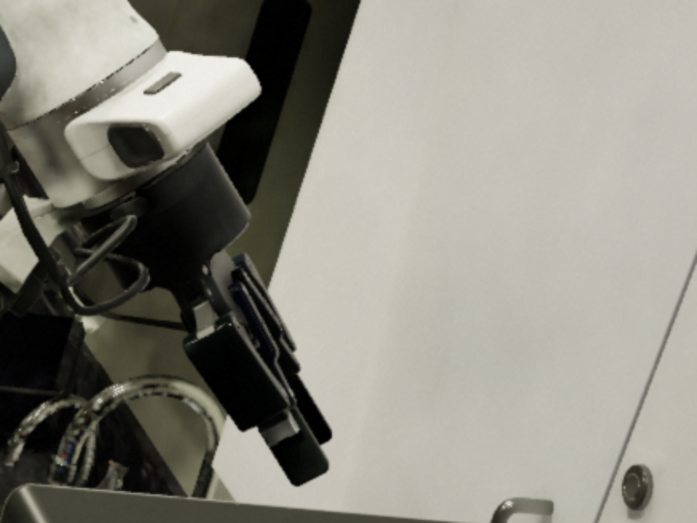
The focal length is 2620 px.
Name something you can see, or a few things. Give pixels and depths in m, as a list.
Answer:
- small side faucet [16, 448]: 2.390 m
- gooseneck faucet spout [198, 402]: 2.186 m

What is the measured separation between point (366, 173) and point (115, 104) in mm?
279

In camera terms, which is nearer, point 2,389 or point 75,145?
point 75,145

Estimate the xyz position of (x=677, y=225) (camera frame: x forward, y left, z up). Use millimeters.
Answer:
(1222, -154, 17)

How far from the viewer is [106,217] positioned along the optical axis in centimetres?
128.2

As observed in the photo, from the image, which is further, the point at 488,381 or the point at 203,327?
the point at 488,381

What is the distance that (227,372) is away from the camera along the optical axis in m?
1.267

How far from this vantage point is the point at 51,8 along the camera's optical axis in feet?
4.098

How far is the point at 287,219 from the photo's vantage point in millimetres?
2244

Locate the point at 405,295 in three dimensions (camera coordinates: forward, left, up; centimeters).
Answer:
(144.4, -3.2, -1.9)

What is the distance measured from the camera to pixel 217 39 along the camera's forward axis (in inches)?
83.40

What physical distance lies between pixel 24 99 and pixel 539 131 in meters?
0.266

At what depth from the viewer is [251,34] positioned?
83.76 inches

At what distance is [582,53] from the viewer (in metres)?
1.314

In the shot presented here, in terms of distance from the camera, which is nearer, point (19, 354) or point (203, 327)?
point (203, 327)

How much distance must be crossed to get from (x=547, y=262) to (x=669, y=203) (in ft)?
0.345

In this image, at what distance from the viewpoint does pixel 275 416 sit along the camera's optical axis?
129.5 cm

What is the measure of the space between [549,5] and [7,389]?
1.398m
